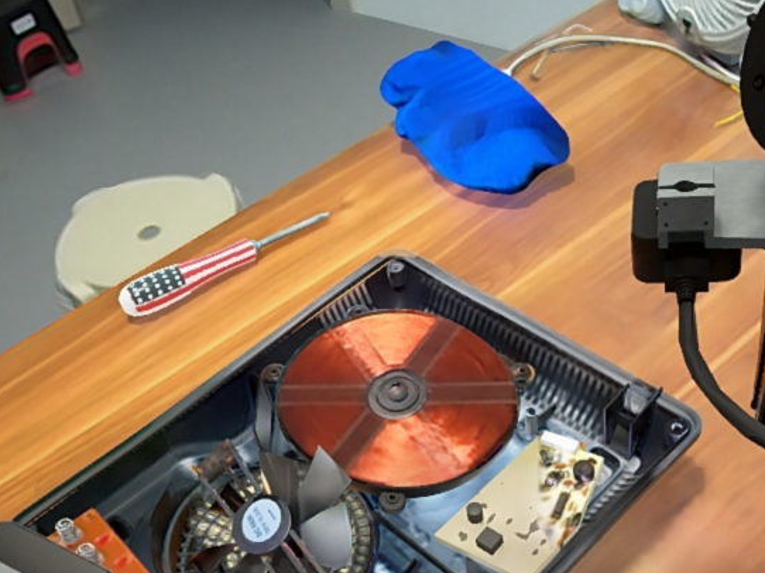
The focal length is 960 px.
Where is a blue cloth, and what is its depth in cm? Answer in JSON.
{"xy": [474, 123], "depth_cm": 85.6}
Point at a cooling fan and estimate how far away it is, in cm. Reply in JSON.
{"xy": [291, 515], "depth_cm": 56.5}
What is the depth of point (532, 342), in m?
0.654
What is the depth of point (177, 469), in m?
0.631
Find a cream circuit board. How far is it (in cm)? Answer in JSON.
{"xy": [546, 520], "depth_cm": 57.4}
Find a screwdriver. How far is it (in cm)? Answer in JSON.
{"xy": [181, 285], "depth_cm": 78.2}
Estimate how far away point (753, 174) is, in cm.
37.6
